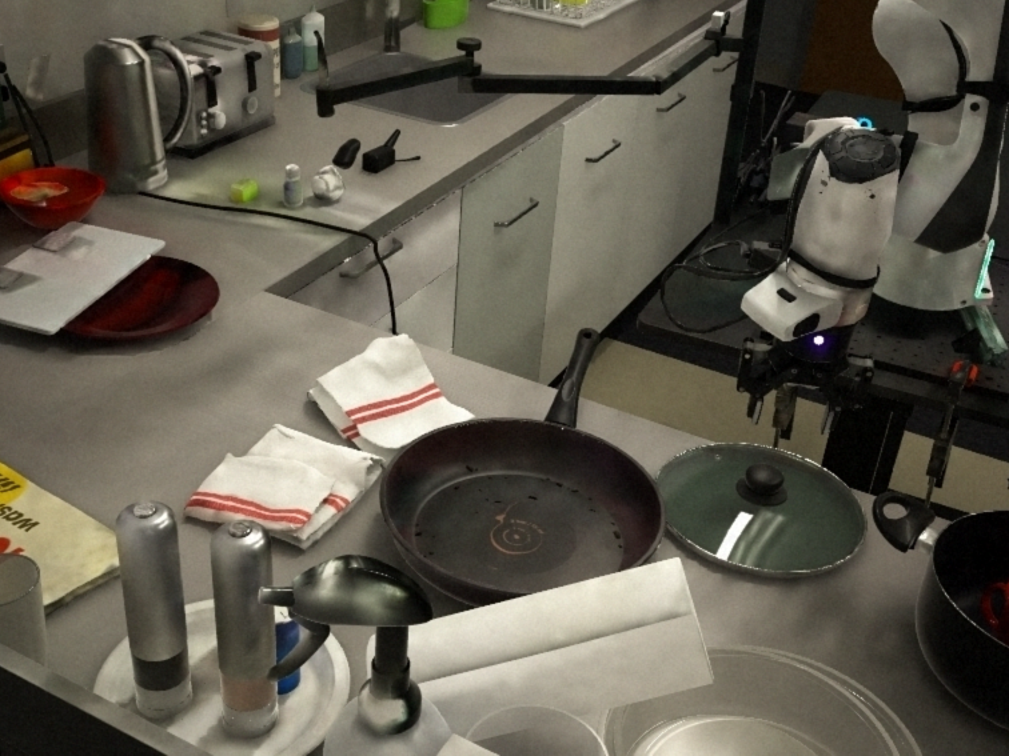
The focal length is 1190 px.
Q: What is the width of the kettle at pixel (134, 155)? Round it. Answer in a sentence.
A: The estimated width of the kettle at pixel (134, 155) is 0.2 m.
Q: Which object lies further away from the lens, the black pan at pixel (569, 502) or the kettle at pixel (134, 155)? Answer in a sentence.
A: In this photo, of the black pan at pixel (569, 502) and the kettle at pixel (134, 155), the more distant one is the kettle.
